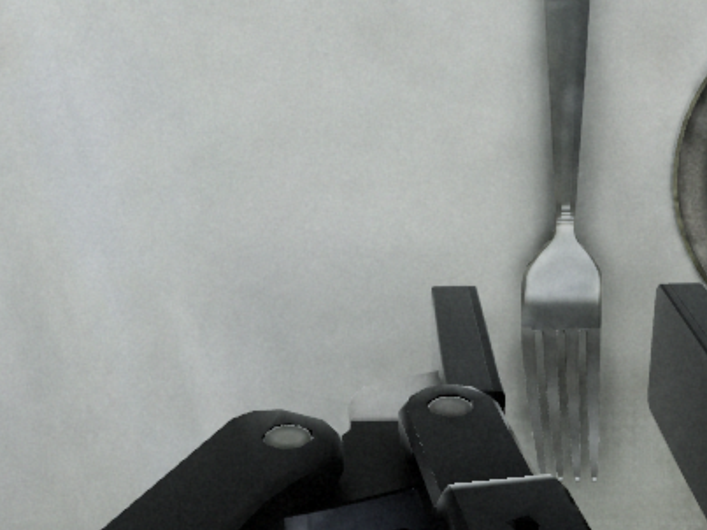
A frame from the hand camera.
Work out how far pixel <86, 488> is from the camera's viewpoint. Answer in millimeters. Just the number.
329
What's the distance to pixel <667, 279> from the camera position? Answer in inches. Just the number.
14.1
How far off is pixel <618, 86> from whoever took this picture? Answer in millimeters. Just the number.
352
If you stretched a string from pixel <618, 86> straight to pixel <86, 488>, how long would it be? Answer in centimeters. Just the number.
20.5
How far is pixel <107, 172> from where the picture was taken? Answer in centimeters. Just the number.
34.9
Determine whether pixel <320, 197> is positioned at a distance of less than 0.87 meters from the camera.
Yes
